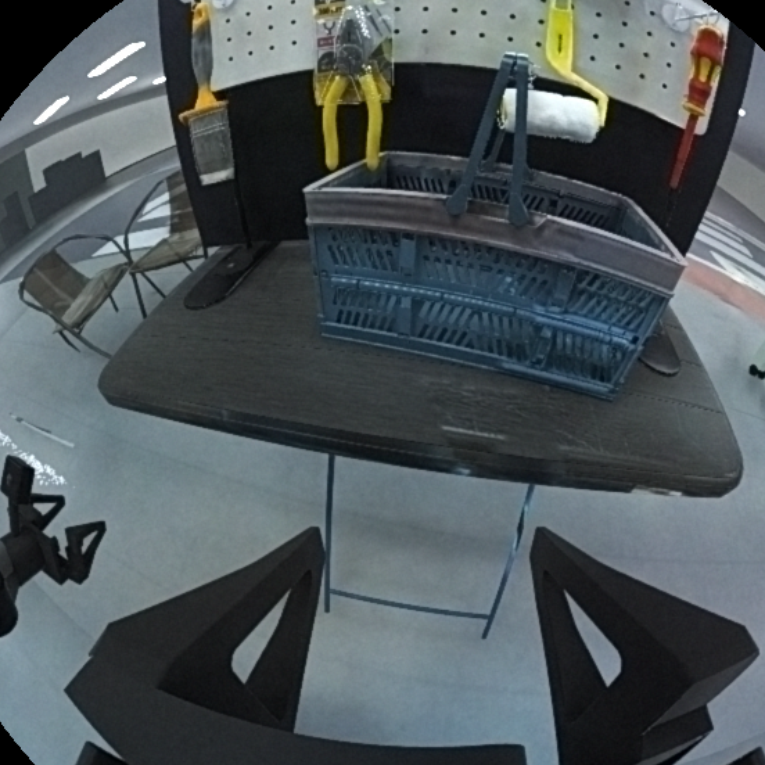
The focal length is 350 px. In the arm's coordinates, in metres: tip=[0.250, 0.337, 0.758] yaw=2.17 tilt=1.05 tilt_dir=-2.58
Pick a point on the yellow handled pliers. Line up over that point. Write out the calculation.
Yellow handled pliers: at (347, 47)
Where the gripper would land: (404, 635)
Error right in the image ≈ -0.071 m
Error up in the image ≈ 0.313 m
Image right, in the arm's axes = (cos(yaw), sin(yaw)) = (cos(2.17), sin(2.17)) = (-0.564, 0.826)
Image up, in the arm's axes = (-sin(yaw), cos(yaw)) = (-0.826, -0.564)
Move = error right · image right + error up · image up = -0.071 · (-0.564, 0.826) + 0.313 · (-0.826, -0.564) = (-0.218, -0.235) m
Goal = tip + move = (0.250, 0.337) + (-0.218, -0.235) = (0.032, 0.102) m
Length of the move = √((-0.218)² + (-0.235)²) = 0.321 m
Lined up already (within 0.02 m)? 0.321 ≥ 0.02, so no
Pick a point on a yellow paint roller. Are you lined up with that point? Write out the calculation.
Yellow paint roller: at (564, 114)
Where the gripper would land: (404, 635)
Error right in the image ≈ 0.106 m
Error up in the image ≈ 0.272 m
Image right, in the arm's axes = (cos(yaw), sin(yaw)) = (cos(2.17), sin(2.17)) = (-0.564, 0.826)
Image up, in the arm's axes = (-sin(yaw), cos(yaw)) = (-0.826, -0.564)
Move = error right · image right + error up · image up = 0.106 · (-0.564, 0.826) + 0.272 · (-0.826, -0.564) = (-0.284, -0.066) m
Goal = tip + move = (0.250, 0.337) + (-0.284, -0.066) = (-0.034, 0.271) m
Length of the move = √((-0.284)² + (-0.066)²) = 0.292 m
Lined up (within 0.02 m)? 0.292 ≥ 0.02, so no
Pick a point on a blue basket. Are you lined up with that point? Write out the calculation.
Blue basket: at (463, 290)
Where the gripper would land: (404, 635)
Error right in the image ≈ 0.032 m
Error up in the image ≈ 0.208 m
Image right, in the arm's axes = (cos(yaw), sin(yaw)) = (cos(2.17), sin(2.17)) = (-0.564, 0.826)
Image up, in the arm's axes = (-sin(yaw), cos(yaw)) = (-0.826, -0.564)
Move = error right · image right + error up · image up = 0.032 · (-0.564, 0.826) + 0.208 · (-0.826, -0.564) = (-0.190, -0.091) m
Goal = tip + move = (0.250, 0.337) + (-0.190, -0.091) = (0.060, 0.246) m
Length of the move = √((-0.190)² + (-0.091)²) = 0.211 m
Lined up (within 0.02 m)? 0.211 ≥ 0.02, so no
